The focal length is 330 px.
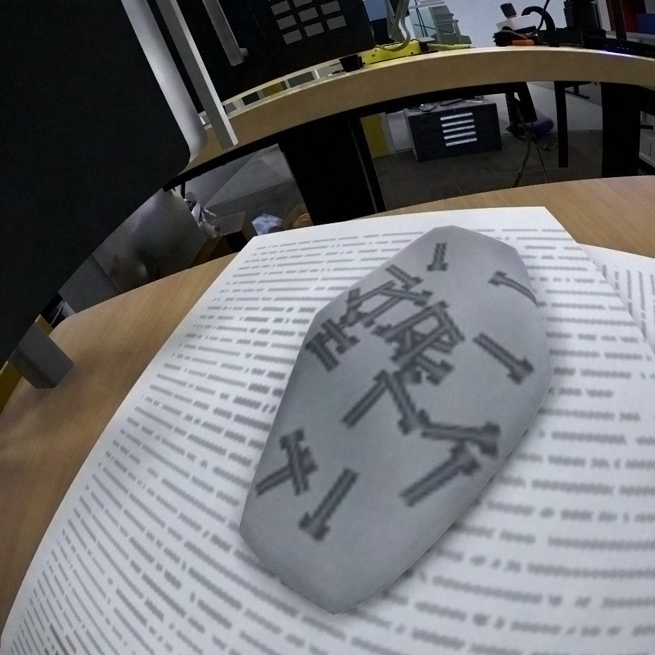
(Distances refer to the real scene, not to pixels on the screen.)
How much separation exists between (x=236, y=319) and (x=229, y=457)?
0.06m

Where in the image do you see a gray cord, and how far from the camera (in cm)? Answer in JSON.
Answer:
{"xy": [392, 36], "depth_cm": 54.5}

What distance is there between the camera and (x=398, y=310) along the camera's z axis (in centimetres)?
7.9

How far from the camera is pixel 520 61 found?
154 mm

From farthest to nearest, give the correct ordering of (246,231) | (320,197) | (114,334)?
(246,231) → (320,197) → (114,334)

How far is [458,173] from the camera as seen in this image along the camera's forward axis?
1905mm

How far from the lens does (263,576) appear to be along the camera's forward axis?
5.8 cm

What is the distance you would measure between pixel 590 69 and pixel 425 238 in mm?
241

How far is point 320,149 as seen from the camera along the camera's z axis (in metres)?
0.34

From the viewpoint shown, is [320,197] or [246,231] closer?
[320,197]

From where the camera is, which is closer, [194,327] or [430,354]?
[430,354]

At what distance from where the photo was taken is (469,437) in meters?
0.05

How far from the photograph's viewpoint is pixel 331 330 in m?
0.08

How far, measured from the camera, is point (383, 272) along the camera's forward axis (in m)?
0.09

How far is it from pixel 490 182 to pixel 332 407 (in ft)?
6.88

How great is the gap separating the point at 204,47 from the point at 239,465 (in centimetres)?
40.7

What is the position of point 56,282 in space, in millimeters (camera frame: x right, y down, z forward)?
(-85, -14, 80)

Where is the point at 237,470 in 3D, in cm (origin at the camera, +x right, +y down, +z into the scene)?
(-2.4, 3.8, 8.0)
